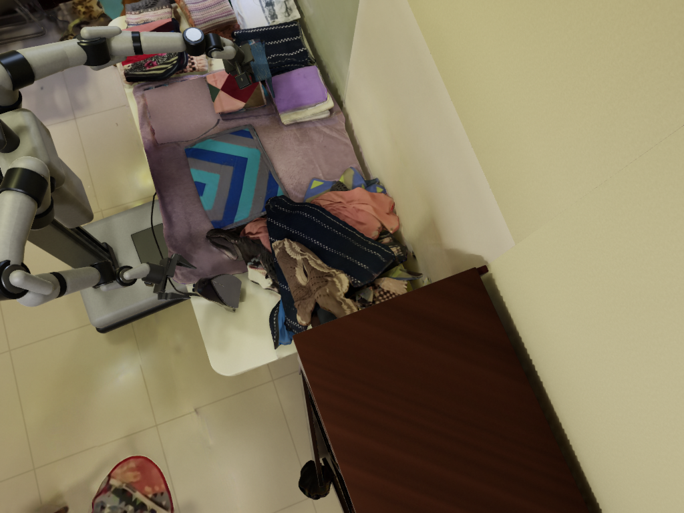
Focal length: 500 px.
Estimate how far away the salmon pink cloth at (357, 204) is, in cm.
172.6
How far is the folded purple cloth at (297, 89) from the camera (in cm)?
189.0
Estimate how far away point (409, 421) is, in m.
1.033
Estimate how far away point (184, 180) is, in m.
1.810
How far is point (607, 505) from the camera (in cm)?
103.5
